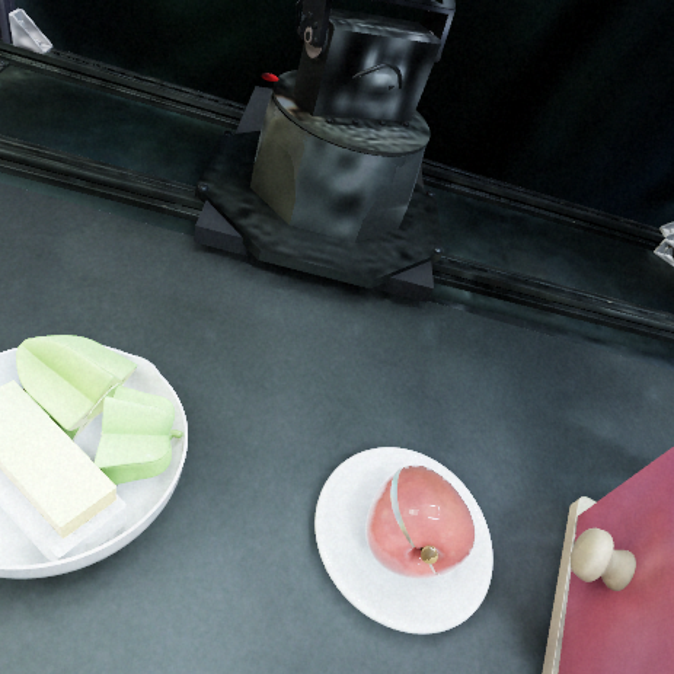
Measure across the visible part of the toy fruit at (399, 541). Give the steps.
True size ~ 4.6 cm
Endpoints: (377, 489), (415, 579)
Size in pixels = sqrt((415 - 377)**2 + (579 - 489)**2) = 98 px
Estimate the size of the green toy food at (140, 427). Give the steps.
True size ~ 4.4 cm
Endpoints: (133, 481), (146, 393)
Size in pixels = sqrt((146 - 133)**2 + (481 - 393)**2) = 89 px
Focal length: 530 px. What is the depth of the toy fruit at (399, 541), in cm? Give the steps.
Depth = focal length * true size / size in pixels = 530 * 4.6 / 98 = 24.9 cm
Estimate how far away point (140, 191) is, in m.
0.40
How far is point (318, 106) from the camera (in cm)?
36.2
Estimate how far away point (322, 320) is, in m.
0.39
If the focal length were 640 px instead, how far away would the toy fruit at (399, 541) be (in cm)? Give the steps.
Depth = focal length * true size / size in pixels = 640 * 4.6 / 98 = 30.0 cm
